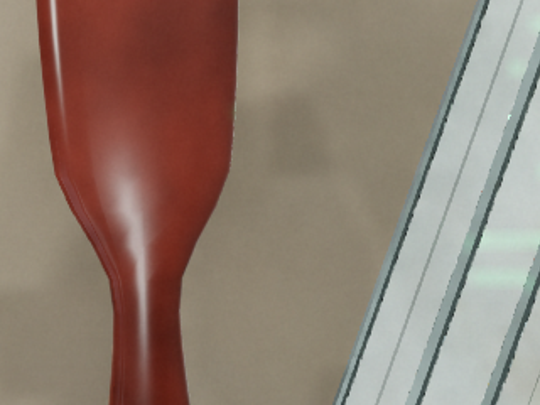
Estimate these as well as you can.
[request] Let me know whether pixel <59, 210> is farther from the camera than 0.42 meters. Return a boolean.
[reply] false
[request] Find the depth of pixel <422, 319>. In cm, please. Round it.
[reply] 37 centimeters, roughly.
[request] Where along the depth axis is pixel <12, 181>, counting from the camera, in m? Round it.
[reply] 0.21 meters.
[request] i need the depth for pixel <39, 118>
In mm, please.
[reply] The camera is 206 millimeters from pixel <39, 118>.
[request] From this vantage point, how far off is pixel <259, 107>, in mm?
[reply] Estimated at 214 millimeters.
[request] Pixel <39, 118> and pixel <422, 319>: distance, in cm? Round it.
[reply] ~21 centimeters
